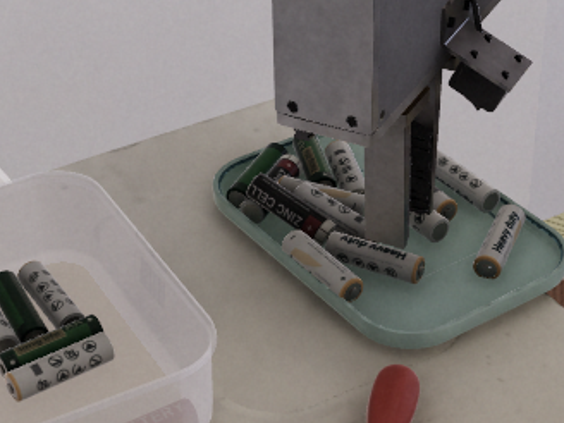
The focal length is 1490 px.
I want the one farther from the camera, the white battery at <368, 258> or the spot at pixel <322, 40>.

The white battery at <368, 258>.

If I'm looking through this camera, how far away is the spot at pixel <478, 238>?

About 75.6 cm.

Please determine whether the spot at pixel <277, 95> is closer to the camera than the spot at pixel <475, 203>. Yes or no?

Yes.

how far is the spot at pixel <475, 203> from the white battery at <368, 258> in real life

About 7.7 cm.

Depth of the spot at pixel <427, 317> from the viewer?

About 70.3 cm.

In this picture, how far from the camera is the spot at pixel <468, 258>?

About 74.0 cm.

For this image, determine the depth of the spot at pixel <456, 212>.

About 76.5 cm.

